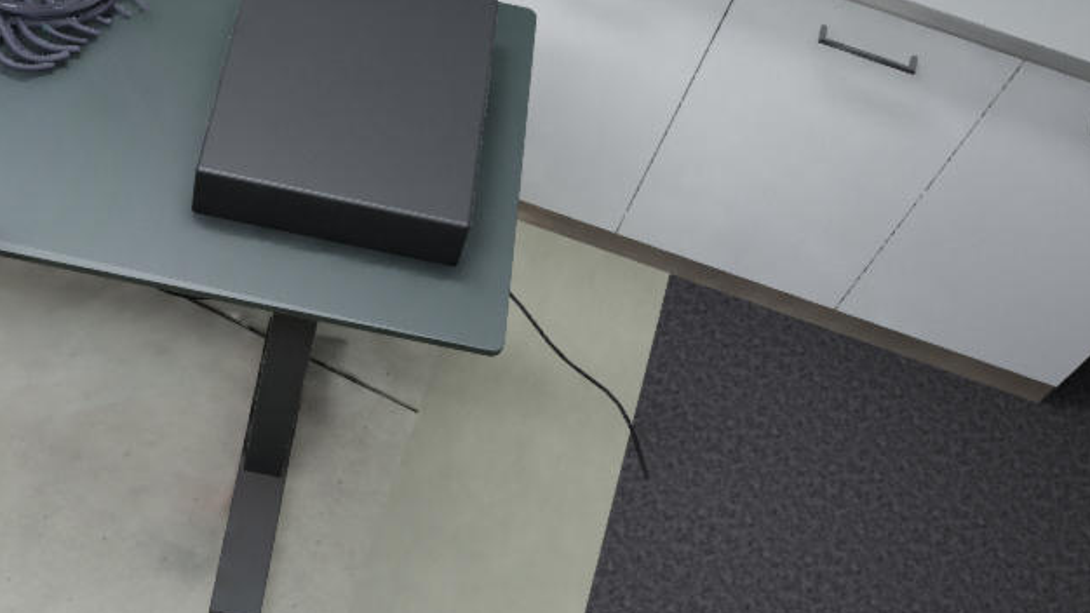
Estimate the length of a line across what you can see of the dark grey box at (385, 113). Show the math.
Actual span ≈ 33.8 cm
Opposite edges: (219, 78), (482, 134)
Span in pixels = √((482 − 219)² + (134 − 78)²) = 269 px
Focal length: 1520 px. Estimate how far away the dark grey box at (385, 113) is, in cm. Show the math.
Distance = focal length × actual span / span in pixels = 1520 × 33.8 / 269 = 191.0 cm
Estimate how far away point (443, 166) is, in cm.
188.2
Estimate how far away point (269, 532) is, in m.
2.67
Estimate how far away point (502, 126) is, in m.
2.05
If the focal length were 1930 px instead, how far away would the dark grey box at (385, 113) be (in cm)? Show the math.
Distance = focal length × actual span / span in pixels = 1930 × 33.8 / 269 = 242.5 cm
